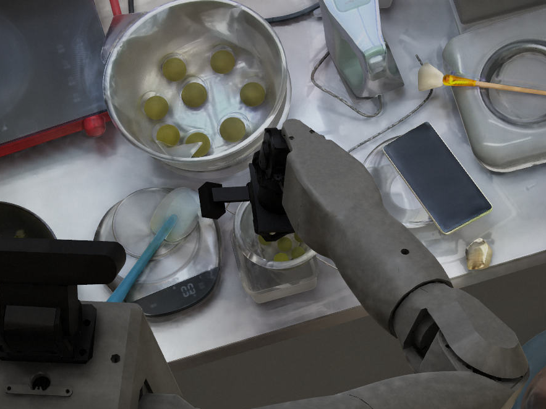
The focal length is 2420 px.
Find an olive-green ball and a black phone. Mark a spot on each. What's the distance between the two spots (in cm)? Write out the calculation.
Olive-green ball: at (195, 92), depth ≈ 339.3 cm
Black phone: at (417, 156), depth ≈ 336.4 cm
Offset in the image plane ≈ 32.3 cm
Depth offset = 339.3 − 336.4 = 2.9 cm
Straight-line distance = √(offset in the image plane² + depth offset²) = √(32.3² + 2.9²) = 32.4 cm
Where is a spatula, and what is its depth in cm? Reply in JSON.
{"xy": [177, 203], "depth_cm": 338.9}
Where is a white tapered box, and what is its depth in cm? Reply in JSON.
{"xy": [353, 63], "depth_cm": 345.5}
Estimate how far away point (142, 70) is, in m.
3.41
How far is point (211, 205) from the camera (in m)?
3.17
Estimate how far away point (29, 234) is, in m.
3.42
